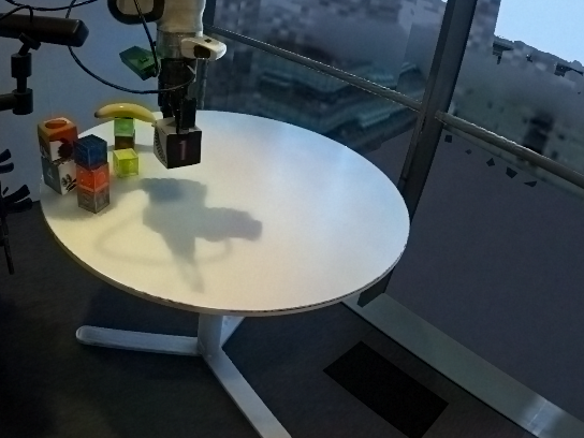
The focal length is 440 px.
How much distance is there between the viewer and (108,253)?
81.5 cm

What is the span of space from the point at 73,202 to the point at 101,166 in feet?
0.44

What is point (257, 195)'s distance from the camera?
1.11 metres

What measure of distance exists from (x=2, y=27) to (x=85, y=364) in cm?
123.7

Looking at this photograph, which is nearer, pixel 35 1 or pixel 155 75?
pixel 155 75

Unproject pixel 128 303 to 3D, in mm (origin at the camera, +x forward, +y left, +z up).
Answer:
(1667, 653, -352)

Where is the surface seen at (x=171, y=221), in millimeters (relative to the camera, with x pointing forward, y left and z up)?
(948, 267, -9)

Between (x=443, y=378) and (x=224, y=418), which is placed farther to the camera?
(x=443, y=378)

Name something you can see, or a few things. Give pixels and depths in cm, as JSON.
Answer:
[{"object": "multicolored picture cube", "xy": [59, 147], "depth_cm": 88.4}]

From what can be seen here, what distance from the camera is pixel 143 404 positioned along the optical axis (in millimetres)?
1308

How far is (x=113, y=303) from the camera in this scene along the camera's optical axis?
1.65 metres

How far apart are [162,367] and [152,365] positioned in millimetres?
35

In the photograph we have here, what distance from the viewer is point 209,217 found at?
0.99 meters

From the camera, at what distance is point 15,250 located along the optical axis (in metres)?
1.74

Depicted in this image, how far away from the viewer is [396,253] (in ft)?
3.27

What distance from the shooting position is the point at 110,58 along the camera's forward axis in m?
1.97

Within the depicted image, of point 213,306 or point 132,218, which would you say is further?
point 132,218

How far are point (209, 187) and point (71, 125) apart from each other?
1.251 ft
